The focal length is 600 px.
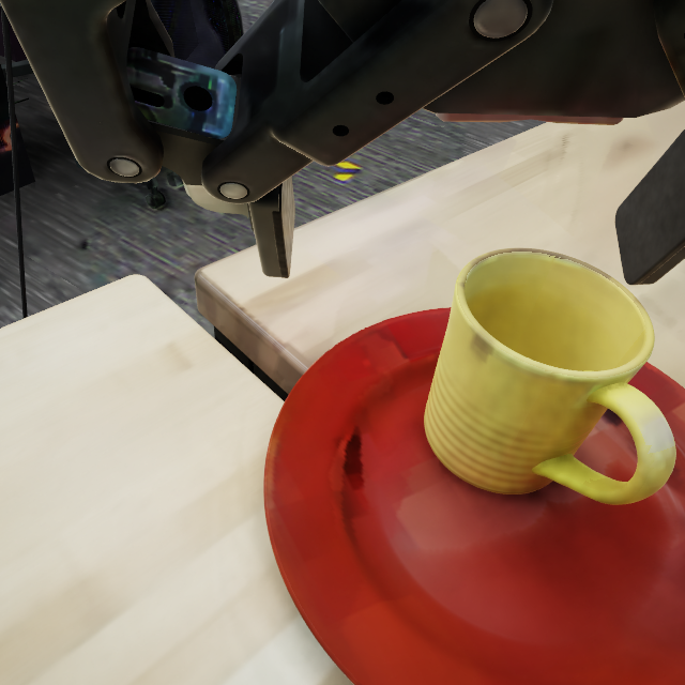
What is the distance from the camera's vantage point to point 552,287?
0.312 m

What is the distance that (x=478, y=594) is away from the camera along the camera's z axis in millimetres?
272

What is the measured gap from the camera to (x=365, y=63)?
2.93 inches

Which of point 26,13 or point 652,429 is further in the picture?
point 652,429

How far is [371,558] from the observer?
277 millimetres

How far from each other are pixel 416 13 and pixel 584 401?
21.8cm

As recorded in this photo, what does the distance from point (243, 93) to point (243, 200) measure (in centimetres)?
1.9

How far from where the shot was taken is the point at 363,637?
23.8 centimetres

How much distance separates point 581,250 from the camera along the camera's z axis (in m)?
0.502

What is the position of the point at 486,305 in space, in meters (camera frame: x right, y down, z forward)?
(0.077, -0.020, 0.318)

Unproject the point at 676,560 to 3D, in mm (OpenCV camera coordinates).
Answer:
(164, 107, 292)

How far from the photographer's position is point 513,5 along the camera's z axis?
6.5 centimetres

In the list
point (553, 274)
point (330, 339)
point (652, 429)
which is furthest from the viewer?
point (330, 339)

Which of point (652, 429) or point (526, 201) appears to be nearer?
point (652, 429)

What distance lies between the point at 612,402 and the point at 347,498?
0.132 meters

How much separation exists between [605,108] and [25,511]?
11.81 inches

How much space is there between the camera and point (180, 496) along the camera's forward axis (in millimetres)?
302
